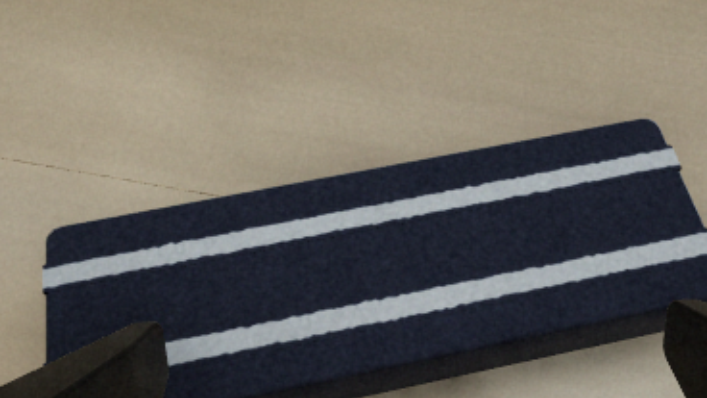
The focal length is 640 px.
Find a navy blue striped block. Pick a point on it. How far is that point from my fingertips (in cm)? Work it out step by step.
Where the fingertips would meet: at (417, 340), depth ~ 11.0 cm
Navy blue striped block: at (396, 260), depth ~ 15.0 cm
Forward = object depth - fingertip depth = 15.0 - 11.0 = 4.0 cm
Right of the fingertips ~ -0.3 cm
Down from the fingertips ~ -1.1 cm
Total distance = sqrt(forward**2 + right**2 + down**2) = sqrt(4.0**2 + (-0.3)**2 + (-1.1)**2) = 4.2 cm
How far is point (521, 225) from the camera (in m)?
0.154
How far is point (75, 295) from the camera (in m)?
0.146
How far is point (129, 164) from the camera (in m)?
0.198
